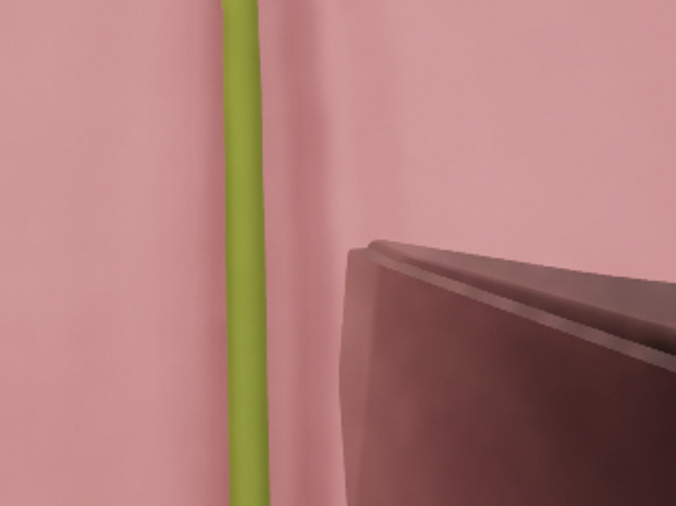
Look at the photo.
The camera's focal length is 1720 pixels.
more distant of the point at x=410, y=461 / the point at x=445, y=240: the point at x=445, y=240
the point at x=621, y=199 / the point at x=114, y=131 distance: 7.1cm
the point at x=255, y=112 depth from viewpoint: 21.0cm
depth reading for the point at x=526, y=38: 25.0cm
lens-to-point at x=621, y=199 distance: 24.1cm
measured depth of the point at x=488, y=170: 24.0cm
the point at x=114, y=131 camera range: 23.4cm
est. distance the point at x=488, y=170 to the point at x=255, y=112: 4.3cm
